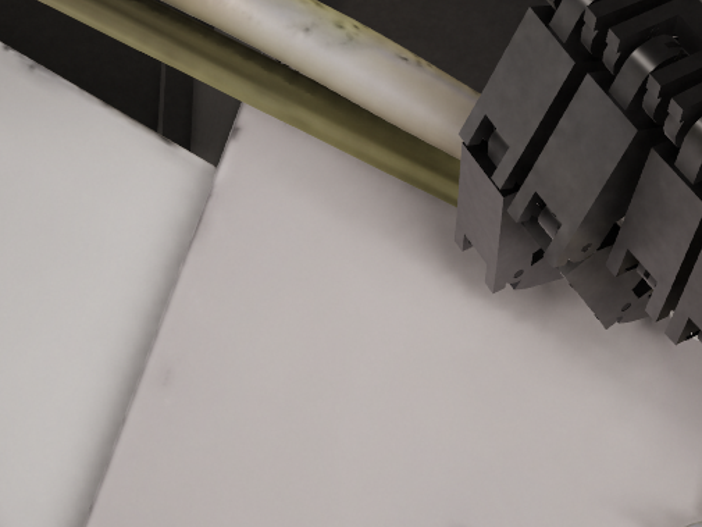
What's the distance to the point at 321,177 from the camera position (inches)? Roughly is fine. Just the number.
28

Need depth of the hammer at 417,107 from the camera. Give it in inches. Roughly is fine. Just the number.
28

Need depth of the point at 132,61 from the camera. Give it in inches. Roughly is fine. Just the number.
48

